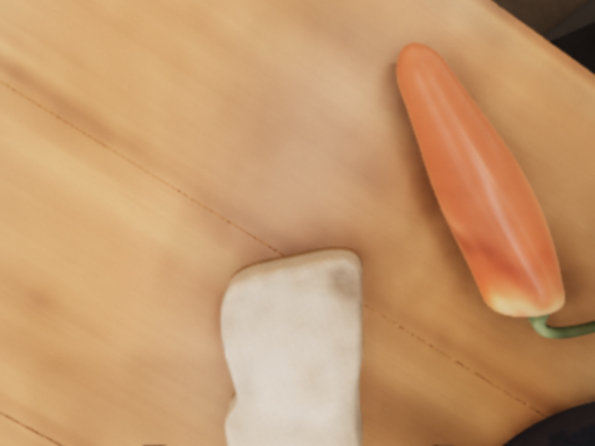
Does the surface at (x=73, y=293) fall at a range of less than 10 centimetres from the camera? No
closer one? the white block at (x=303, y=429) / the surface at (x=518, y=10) white block at (x=303, y=429)
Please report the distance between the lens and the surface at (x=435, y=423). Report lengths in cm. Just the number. 24.9
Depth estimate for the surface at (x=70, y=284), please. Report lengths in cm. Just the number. 23.5
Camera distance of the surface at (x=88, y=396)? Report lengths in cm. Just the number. 24.4
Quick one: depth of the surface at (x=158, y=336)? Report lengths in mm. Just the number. 240
